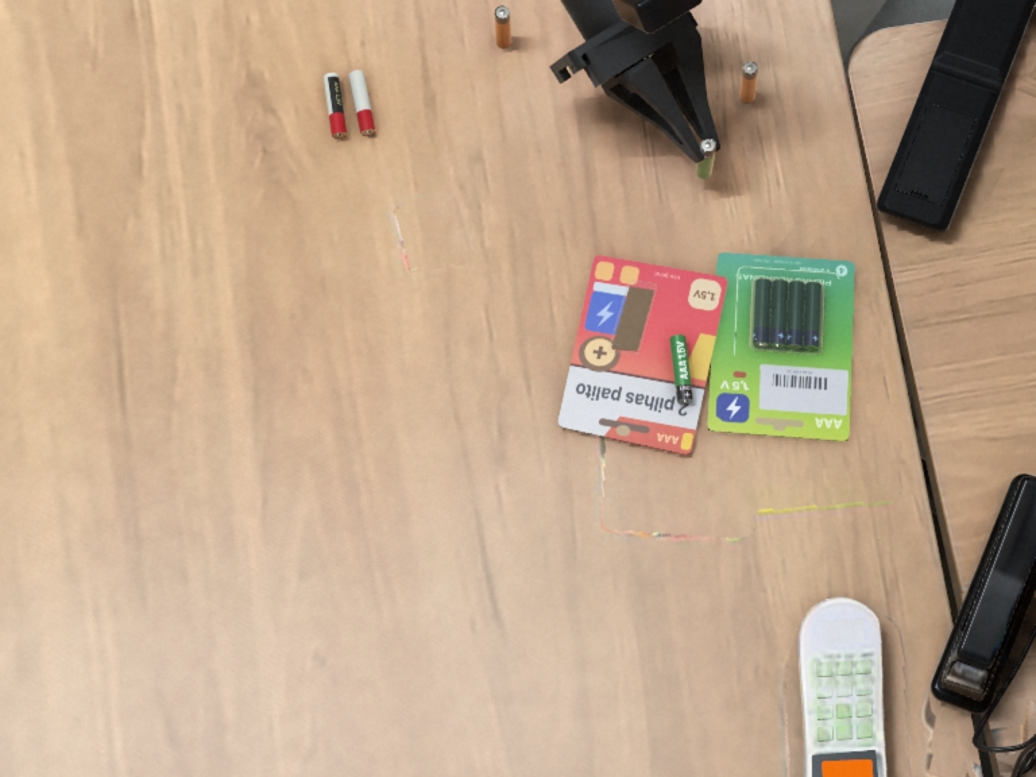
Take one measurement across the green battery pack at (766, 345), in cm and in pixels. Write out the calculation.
Real span ≈ 8.6 cm
Opposite edges: (714, 342), (852, 350)
Span in the image = √((852 − 714)² + (350 − 342)²) = 138 px
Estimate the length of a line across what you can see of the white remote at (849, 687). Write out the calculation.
Real span ≈ 5.0 cm
Opposite edges: (799, 689), (883, 686)
Span in the image = √((883 − 799)² + (689 − 686)²) = 84 px
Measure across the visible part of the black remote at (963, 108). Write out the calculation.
Real span ≈ 4.9 cm
Opposite edges: (920, 91), (991, 119)
Span in the image = √((991 − 920)² + (119 − 91)²) = 76 px
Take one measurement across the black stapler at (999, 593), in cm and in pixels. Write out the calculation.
Real span ≈ 3.7 cm
Opposite edges: (971, 582), (1029, 605)
Span in the image = √((1029 − 971)² + (605 − 582)²) = 62 px
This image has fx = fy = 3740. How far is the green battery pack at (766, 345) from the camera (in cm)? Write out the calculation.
Distance from the camera = focal length × real span ÷ span in the image = 3740 × 8.6 ÷ 138 = 233.1 cm
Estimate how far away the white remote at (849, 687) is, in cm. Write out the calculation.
Distance from the camera = focal length × real span ÷ span in the image = 3740 × 5.0 ÷ 84 = 222.6 cm
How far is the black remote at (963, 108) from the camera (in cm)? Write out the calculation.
Distance from the camera = focal length × real span ÷ span in the image = 3740 × 4.9 ÷ 76 = 241.1 cm
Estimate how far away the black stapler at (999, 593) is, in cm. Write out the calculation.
Distance from the camera = focal length × real span ÷ span in the image = 3740 × 3.7 ÷ 62 = 223.2 cm
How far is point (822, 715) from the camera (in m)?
2.256
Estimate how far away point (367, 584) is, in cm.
232.6
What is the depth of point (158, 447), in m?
2.367
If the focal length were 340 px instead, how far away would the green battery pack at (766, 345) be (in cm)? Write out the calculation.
Distance from the camera = focal length × real span ÷ span in the image = 340 × 8.6 ÷ 138 = 21.2 cm
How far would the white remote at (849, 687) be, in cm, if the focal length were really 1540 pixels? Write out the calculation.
Distance from the camera = focal length × real span ÷ span in the image = 1540 × 5.0 ÷ 84 = 91.7 cm
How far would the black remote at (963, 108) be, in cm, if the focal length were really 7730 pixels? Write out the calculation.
Distance from the camera = focal length × real span ÷ span in the image = 7730 × 4.9 ÷ 76 = 498.4 cm
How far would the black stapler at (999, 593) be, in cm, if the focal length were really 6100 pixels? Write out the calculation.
Distance from the camera = focal length × real span ÷ span in the image = 6100 × 3.7 ÷ 62 = 364.0 cm
